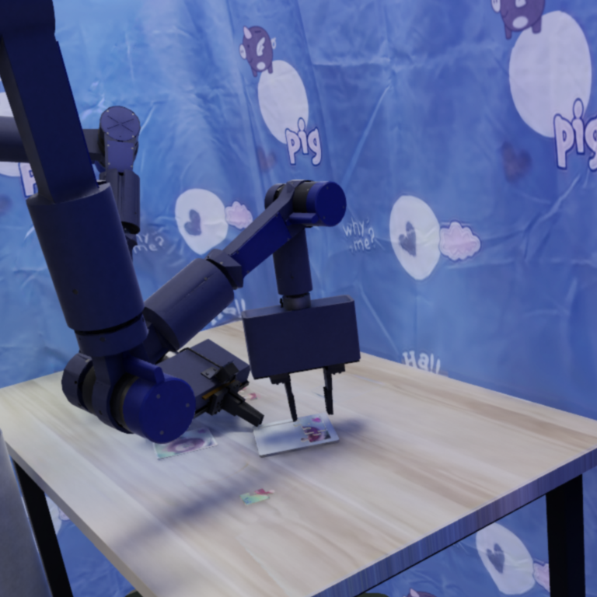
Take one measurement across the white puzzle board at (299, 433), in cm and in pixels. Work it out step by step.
Physical span: about 11.1 cm
Edge pixels: (255, 442), (333, 427)
Apparent span = sqrt((333 - 255)^2 + (442 - 427)^2) = 79 px
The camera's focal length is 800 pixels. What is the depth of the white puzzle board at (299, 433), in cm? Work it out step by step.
Depth = focal length * physical span / apparent span = 800 * 11.1 / 79 = 112.4 cm
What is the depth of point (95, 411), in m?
0.79
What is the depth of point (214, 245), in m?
1.70
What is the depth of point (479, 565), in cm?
138.8
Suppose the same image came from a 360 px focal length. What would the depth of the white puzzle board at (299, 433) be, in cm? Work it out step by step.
Depth = focal length * physical span / apparent span = 360 * 11.1 / 79 = 50.6 cm
